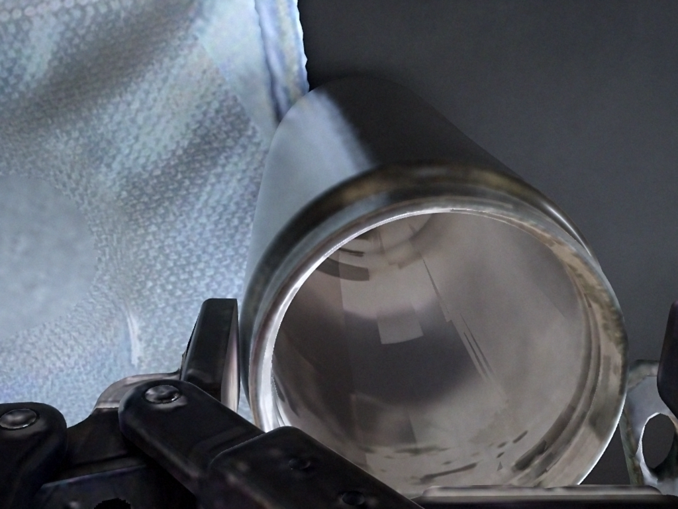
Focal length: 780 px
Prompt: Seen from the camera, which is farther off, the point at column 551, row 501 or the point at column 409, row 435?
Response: The point at column 409, row 435.

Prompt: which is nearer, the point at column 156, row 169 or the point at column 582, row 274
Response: The point at column 582, row 274.

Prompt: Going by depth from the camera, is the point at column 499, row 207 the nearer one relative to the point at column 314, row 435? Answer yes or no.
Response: Yes.

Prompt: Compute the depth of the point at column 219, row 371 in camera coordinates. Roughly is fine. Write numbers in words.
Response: Twelve centimetres.

